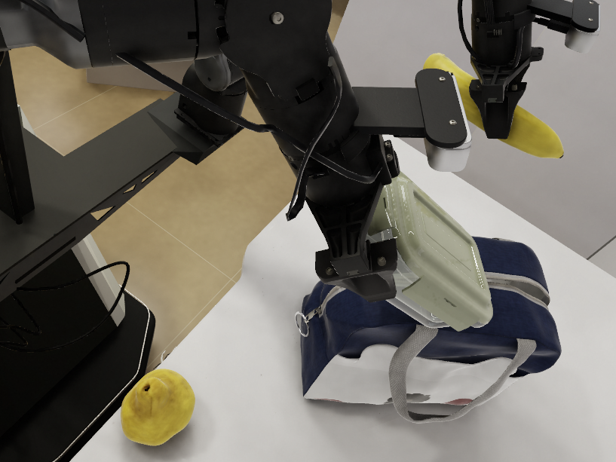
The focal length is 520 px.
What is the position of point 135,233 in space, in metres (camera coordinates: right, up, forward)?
(-0.523, -0.006, 1.575)

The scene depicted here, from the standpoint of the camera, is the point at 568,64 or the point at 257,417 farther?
the point at 568,64

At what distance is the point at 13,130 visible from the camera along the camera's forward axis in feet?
1.829

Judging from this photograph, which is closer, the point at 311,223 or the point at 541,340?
the point at 541,340

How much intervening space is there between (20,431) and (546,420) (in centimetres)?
97.4

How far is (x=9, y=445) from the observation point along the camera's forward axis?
3.405ft

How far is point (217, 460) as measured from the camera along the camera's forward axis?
1.802 ft

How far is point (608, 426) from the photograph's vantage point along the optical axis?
71.7 centimetres

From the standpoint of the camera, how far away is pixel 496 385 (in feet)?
1.684

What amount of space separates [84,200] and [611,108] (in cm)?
125.0

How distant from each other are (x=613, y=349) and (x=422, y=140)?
992 mm

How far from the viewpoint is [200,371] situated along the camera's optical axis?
60.0cm

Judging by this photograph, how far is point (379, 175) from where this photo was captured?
342mm

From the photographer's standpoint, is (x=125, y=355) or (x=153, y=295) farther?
(x=153, y=295)

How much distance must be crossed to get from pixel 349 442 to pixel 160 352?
0.900 metres

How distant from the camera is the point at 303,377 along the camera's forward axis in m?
0.611

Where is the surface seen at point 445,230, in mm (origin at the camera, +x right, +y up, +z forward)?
(115, 1, 437)
